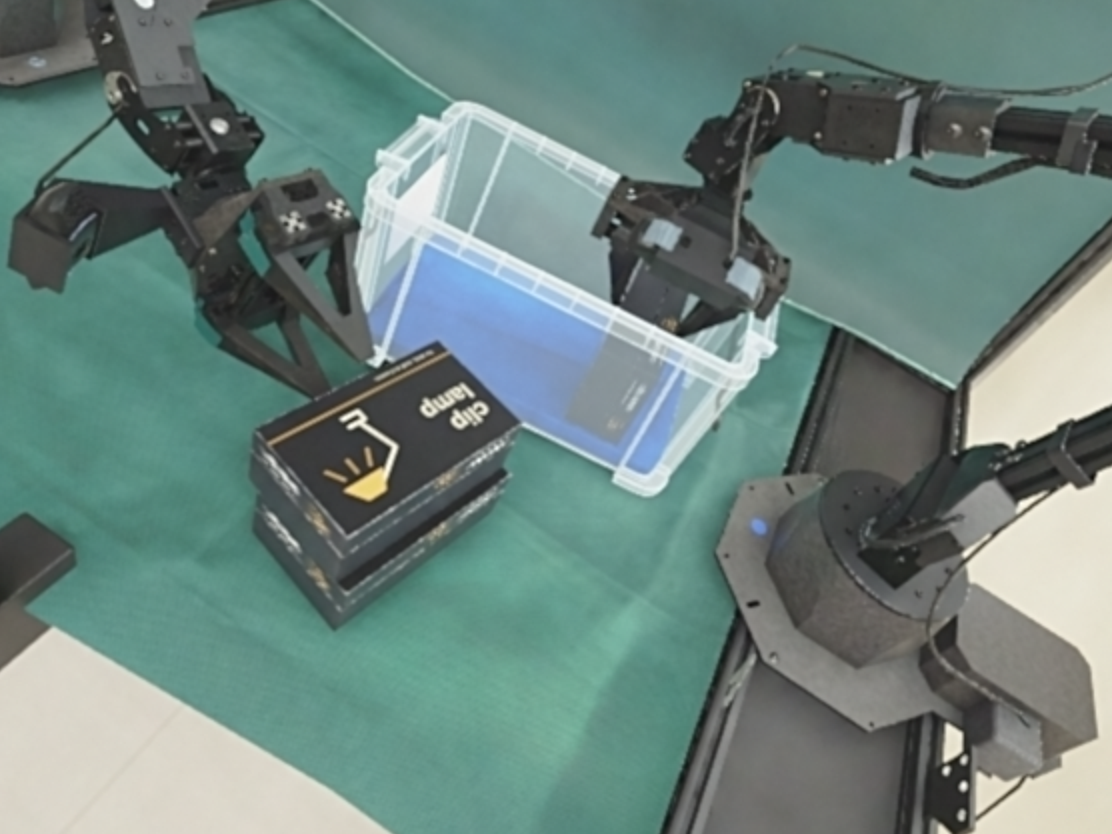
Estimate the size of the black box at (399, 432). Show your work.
Actual size ≈ 14.8 cm
Edges: (280, 516), (477, 378)
Size in pixels = √((477 - 280)² + (516 - 378)²) = 241 px
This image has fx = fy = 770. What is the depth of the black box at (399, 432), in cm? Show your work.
Depth = focal length · actual size / size in pixels = 770 · 14.8 / 241 = 47.3 cm
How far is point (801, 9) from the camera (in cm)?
80.2
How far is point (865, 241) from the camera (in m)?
0.890
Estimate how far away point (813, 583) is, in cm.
55.6
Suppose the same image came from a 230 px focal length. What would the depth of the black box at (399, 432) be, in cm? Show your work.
Depth = focal length · actual size / size in pixels = 230 · 14.8 / 241 = 14.1 cm
